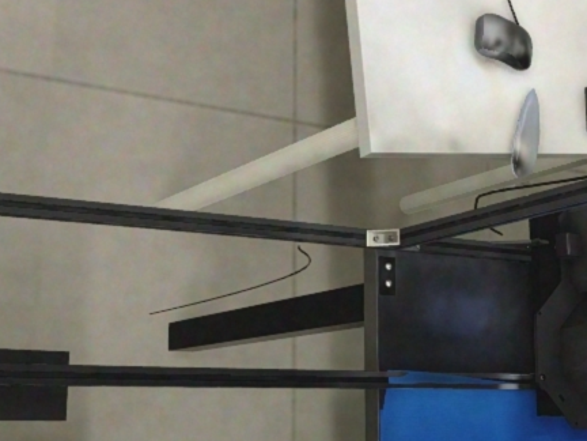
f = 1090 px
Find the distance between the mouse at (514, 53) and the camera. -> Roughly 1.47 m.
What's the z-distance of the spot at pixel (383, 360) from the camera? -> Roughly 1.29 m.
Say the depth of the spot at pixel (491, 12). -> Roughly 1.50 m.
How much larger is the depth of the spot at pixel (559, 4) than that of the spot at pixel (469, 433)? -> Roughly 0.24 m.
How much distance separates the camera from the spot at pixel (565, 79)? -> Roughly 1.56 m.
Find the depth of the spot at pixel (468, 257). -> Roughly 1.38 m.
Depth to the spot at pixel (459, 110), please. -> Roughly 1.44 m.
